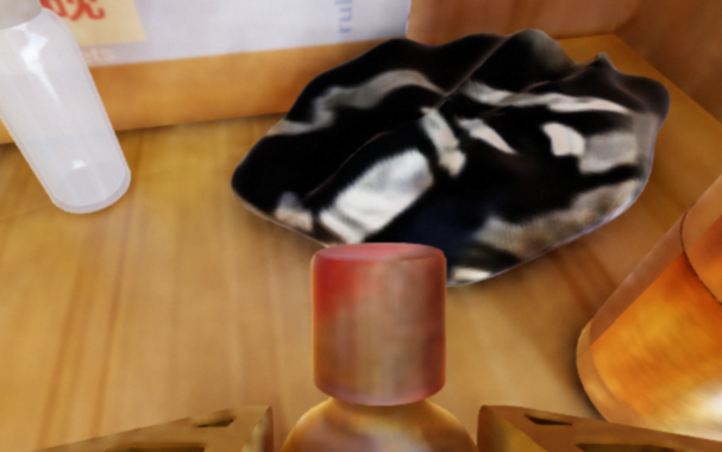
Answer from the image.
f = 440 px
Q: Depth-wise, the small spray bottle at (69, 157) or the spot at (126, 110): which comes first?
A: The small spray bottle at (69, 157) is nearer.
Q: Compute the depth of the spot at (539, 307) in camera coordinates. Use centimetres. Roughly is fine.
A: I'd say 14 cm.
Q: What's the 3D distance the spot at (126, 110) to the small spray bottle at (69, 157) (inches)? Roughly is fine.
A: roughly 2 in
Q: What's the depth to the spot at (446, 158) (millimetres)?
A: Looks like 140 mm.
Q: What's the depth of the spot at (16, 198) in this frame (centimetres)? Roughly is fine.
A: Its depth is about 16 cm.
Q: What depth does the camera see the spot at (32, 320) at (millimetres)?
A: Roughly 131 mm from the viewpoint.
